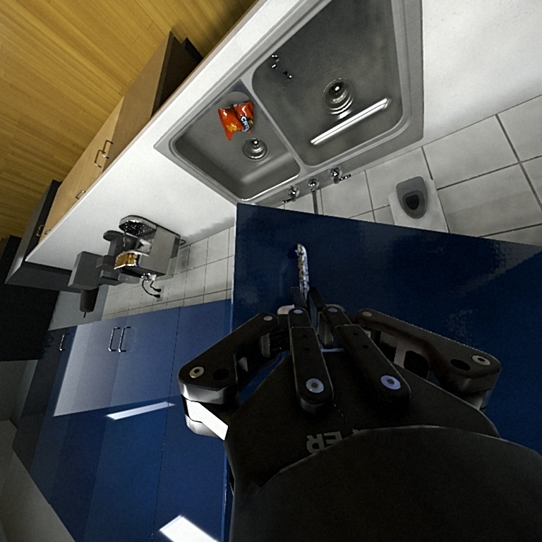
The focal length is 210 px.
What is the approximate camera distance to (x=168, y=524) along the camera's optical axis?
580 mm

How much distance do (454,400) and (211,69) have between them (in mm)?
800

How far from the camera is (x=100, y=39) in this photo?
3.779ft

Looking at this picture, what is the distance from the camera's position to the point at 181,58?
3.531 ft

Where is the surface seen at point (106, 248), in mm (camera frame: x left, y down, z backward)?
(1240, -173, -1613)

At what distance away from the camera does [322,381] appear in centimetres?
7.3

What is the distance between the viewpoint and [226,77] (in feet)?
1.925

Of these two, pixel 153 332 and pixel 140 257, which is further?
pixel 140 257

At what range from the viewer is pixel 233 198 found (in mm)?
1088

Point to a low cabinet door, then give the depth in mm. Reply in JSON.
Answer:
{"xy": [77, 184], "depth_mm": 1481}

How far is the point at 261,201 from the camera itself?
1.104 metres

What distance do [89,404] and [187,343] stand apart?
30.41 inches

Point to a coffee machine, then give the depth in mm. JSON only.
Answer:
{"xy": [151, 248], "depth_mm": 1238}

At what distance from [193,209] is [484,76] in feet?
3.909

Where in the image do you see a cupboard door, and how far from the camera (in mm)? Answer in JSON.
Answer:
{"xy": [117, 514], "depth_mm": 707}

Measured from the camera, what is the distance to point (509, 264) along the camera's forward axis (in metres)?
0.277

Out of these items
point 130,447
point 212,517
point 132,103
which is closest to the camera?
point 212,517

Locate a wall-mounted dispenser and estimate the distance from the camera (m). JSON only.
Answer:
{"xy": [413, 192], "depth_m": 0.680}

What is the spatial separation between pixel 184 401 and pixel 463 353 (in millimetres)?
117

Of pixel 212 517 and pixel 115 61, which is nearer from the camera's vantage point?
pixel 212 517

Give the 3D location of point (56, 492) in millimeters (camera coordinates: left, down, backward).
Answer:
(999, 1029, -996)
